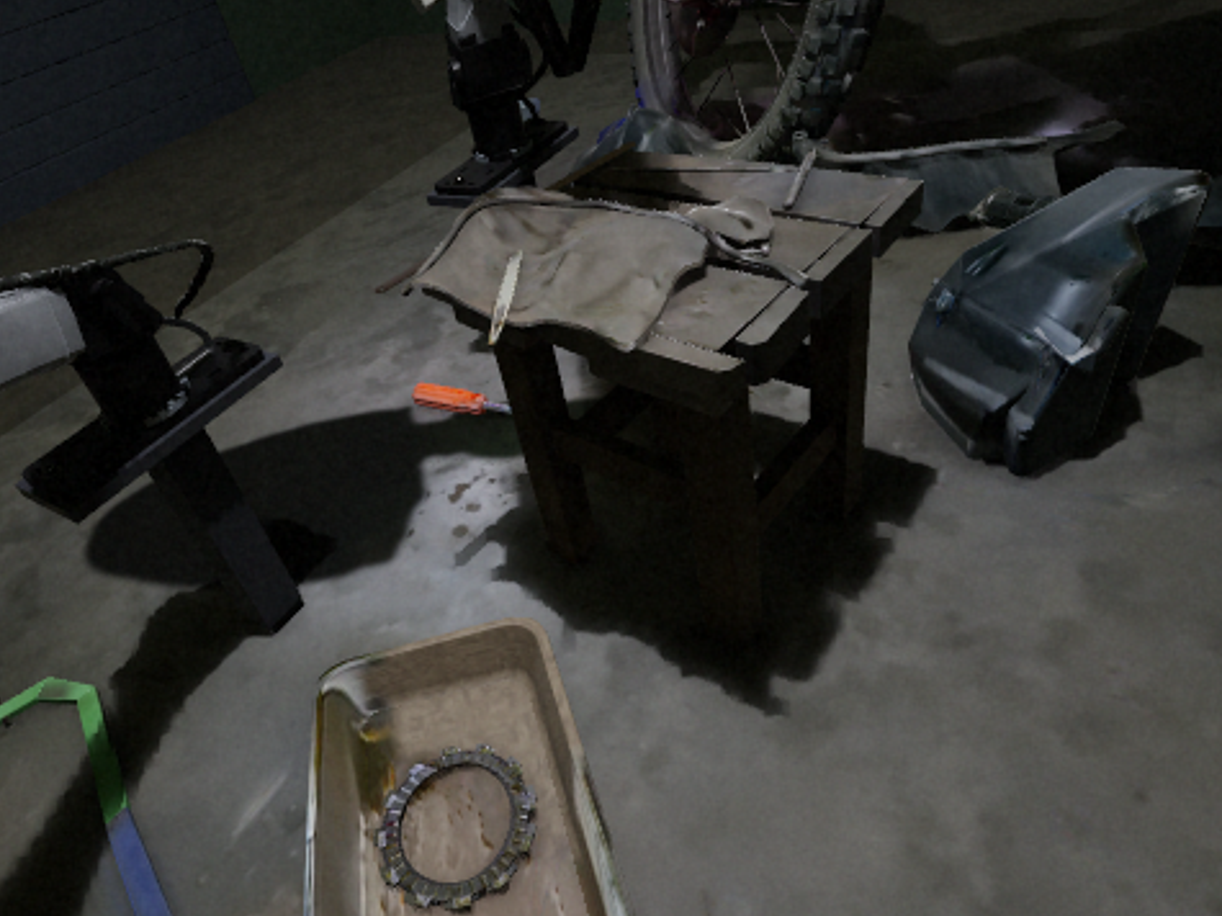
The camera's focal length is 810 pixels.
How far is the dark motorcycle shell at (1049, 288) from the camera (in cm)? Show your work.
True size ≈ 27.4 cm
Opposite edges: (980, 460), (1094, 180)
Size in the image = sqrt((1094 - 980)^2 + (460 - 180)^2) = 302 px
Depth = focal length * true size / size in the image = 810 * 27.4 / 302 = 73.5 cm
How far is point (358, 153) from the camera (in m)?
1.989
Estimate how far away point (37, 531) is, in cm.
102.5
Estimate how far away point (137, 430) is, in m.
0.638
